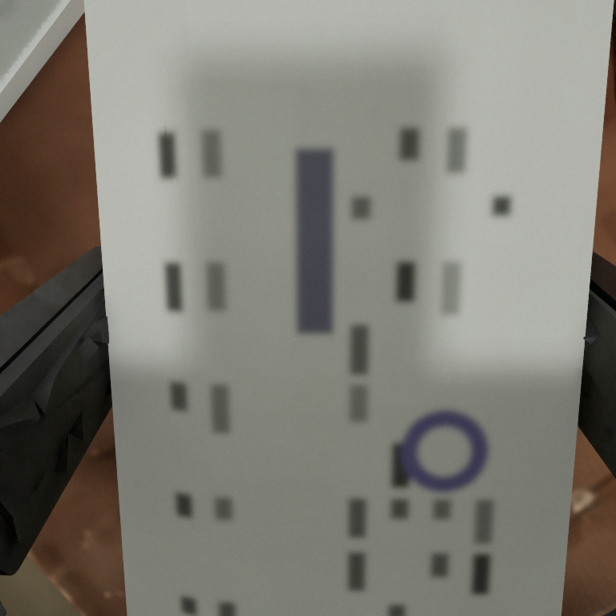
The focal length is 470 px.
camera range to pixel (x=199, y=343): 5.4 cm
pixel (x=251, y=435) depth (from camera): 5.5 cm
pixel (x=544, y=85) distance from lens: 4.9 cm
sensor-to-pixel (x=213, y=529) distance: 5.7 cm
camera-to-pixel (x=374, y=504) distance: 5.6 cm
depth of pixel (x=136, y=91): 5.1 cm
pixel (x=316, y=213) depth: 5.1 cm
